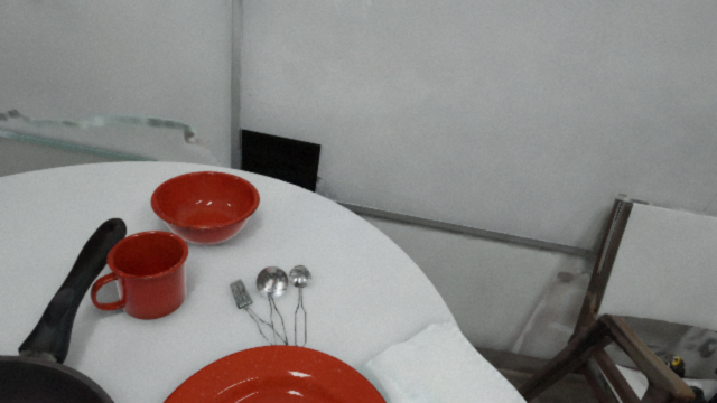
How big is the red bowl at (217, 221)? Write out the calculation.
Real size: about 15.3 cm
Edge pixels: (152, 208), (256, 208)
Apparent size = 256 - 152 = 104 px
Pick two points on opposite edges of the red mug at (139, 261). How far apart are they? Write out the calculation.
Real size: about 11.0 cm
Edge pixels: (136, 317), (141, 231)
Apparent size = sqrt((141 - 136)^2 + (317 - 231)^2) = 86 px
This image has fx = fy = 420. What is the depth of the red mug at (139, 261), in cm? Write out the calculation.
Distance = focal length * real size / apparent size = 420 * 11.0 / 86 = 53.7 cm
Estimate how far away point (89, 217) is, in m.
0.68
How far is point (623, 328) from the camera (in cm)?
89.5
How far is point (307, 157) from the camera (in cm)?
107.8
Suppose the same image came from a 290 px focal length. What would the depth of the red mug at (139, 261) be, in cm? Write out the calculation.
Distance = focal length * real size / apparent size = 290 * 11.0 / 86 = 37.1 cm
